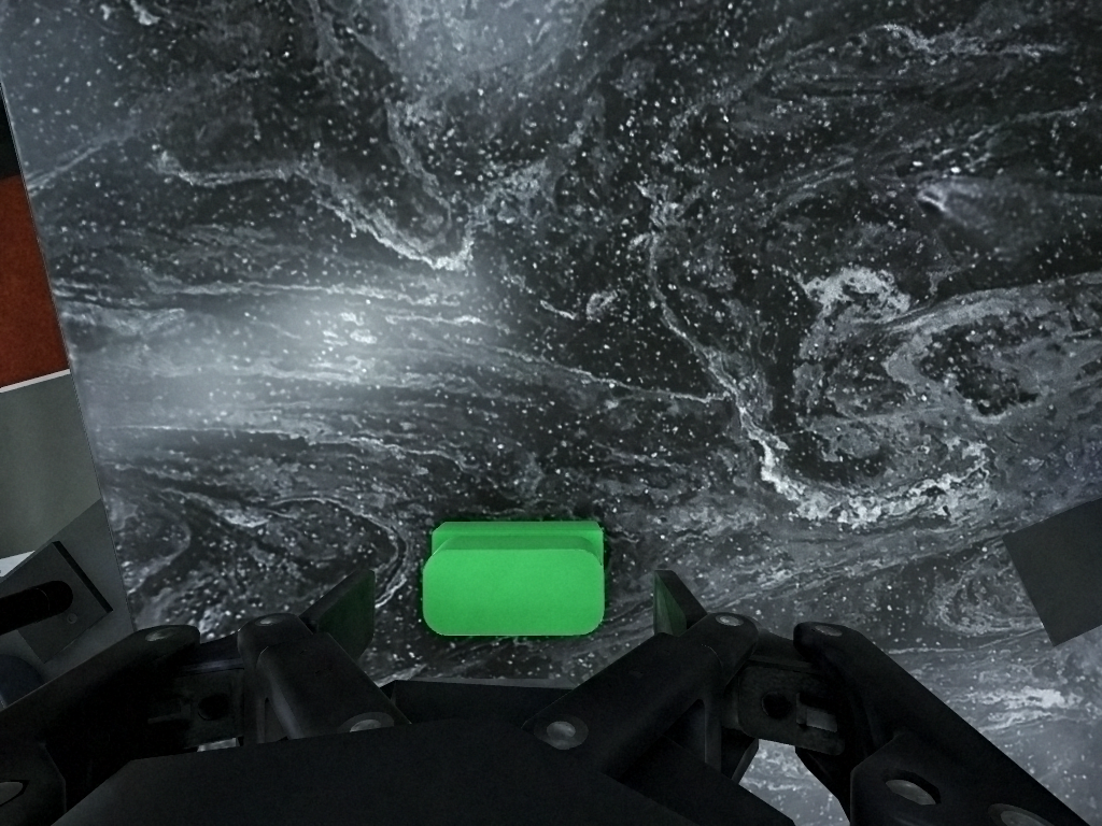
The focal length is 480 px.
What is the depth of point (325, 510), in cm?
19.5
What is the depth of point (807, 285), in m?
0.20
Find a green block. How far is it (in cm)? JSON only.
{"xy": [492, 577], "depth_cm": 15.6}
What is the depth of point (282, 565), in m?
0.19
